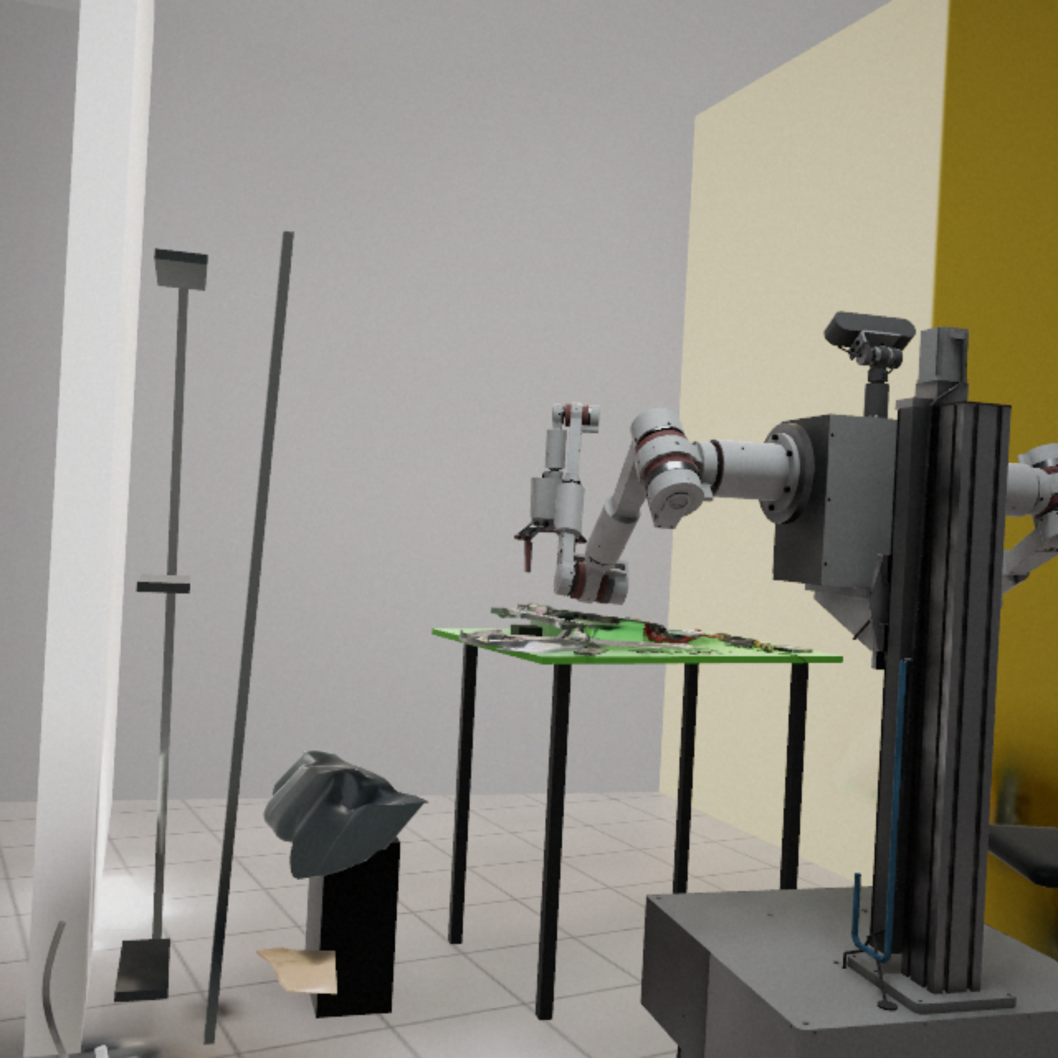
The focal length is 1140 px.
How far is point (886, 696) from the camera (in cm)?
172.9
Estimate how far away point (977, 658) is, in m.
1.646
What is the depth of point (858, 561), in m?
1.822
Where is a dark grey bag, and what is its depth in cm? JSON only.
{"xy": [344, 800], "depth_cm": 239.1}
